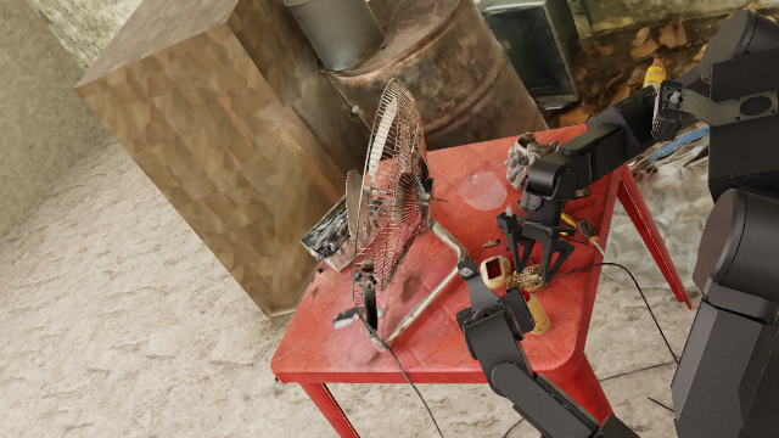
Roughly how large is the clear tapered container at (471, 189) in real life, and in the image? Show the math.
True size: about 8.6 cm
Opposite edges: (469, 205), (497, 177)
Apparent size = sqrt((497 - 469)^2 + (205 - 177)^2) = 40 px
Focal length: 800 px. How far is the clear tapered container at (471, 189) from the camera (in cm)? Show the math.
Depth = focal length * true size / apparent size = 800 * 8.6 / 40 = 172.0 cm
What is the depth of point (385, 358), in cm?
160.5
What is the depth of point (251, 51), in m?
2.265
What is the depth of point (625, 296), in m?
2.281
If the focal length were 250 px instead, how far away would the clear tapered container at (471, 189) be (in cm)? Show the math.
Depth = focal length * true size / apparent size = 250 * 8.6 / 40 = 53.8 cm
